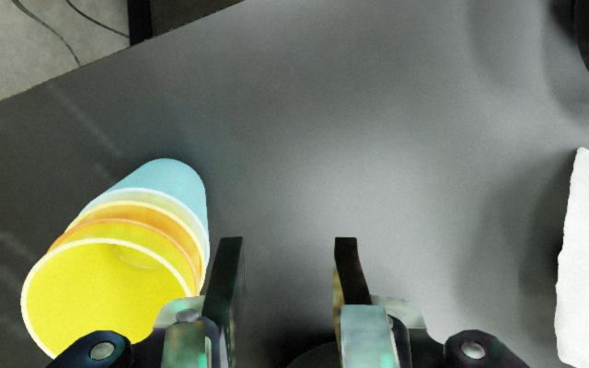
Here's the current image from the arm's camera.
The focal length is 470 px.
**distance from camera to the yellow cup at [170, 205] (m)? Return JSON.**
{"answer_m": 0.256}

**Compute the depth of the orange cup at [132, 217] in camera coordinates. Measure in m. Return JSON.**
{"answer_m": 0.226}

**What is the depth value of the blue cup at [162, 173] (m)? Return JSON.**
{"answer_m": 0.296}

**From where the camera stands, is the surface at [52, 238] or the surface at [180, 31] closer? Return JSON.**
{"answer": "surface at [180, 31]"}

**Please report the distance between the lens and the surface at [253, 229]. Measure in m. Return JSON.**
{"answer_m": 0.366}

